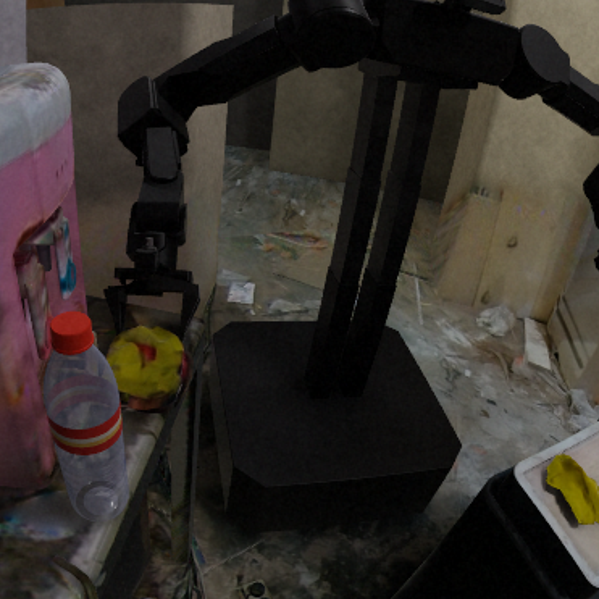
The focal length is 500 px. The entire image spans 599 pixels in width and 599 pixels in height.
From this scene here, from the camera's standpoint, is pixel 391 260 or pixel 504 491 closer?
pixel 504 491

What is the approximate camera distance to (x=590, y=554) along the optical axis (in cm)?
51.0

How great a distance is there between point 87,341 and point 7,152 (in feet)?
0.478

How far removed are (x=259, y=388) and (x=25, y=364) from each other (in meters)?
0.953

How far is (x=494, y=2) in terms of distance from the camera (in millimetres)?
636

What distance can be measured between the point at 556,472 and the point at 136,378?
56.8 cm

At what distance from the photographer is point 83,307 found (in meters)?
0.594

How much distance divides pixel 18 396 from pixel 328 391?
0.989 meters

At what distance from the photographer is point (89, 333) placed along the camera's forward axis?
0.323m

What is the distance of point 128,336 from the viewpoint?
0.616 m

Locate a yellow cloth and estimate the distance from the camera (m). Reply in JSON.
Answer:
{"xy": [588, 501], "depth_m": 0.567}

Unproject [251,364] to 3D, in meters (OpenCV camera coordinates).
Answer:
(-0.133, 0.178, 1.365)

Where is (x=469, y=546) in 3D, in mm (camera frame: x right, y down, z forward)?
(265, 351, 650)

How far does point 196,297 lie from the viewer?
62.5cm

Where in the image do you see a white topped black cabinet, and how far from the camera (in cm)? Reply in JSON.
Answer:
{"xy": [483, 564], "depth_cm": 62.0}

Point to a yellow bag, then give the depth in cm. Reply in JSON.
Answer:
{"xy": [147, 383], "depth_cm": 54.5}

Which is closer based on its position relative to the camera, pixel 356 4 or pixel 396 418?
pixel 356 4

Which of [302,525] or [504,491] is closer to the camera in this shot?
[504,491]

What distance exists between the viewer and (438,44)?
72.4 centimetres

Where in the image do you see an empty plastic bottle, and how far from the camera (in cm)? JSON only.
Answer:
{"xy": [94, 456], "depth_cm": 36.0}

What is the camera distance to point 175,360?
0.591 meters
